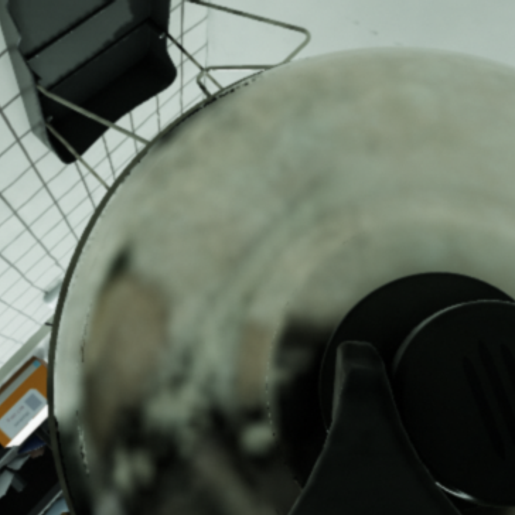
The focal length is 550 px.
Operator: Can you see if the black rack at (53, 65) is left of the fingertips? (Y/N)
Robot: Y.
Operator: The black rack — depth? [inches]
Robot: 16.3
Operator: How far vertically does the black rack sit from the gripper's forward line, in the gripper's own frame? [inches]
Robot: 1.5 up
